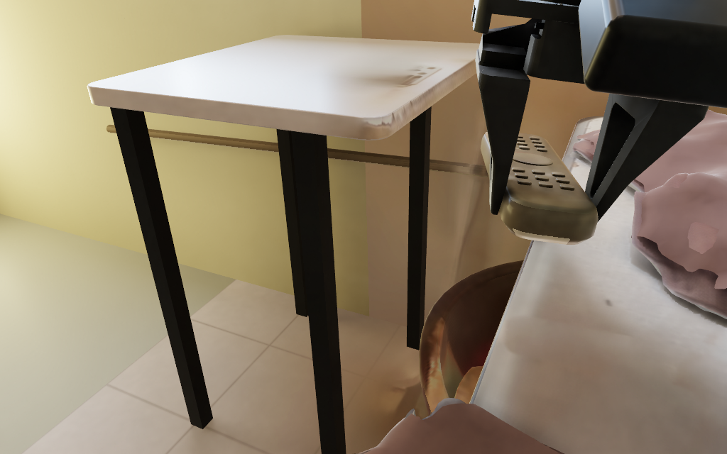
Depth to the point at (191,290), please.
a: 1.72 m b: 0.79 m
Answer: a
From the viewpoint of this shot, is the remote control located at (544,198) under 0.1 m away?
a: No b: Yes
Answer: a
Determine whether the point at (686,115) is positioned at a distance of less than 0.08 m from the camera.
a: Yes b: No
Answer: b
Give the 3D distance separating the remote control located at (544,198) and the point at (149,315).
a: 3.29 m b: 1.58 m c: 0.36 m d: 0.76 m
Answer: b
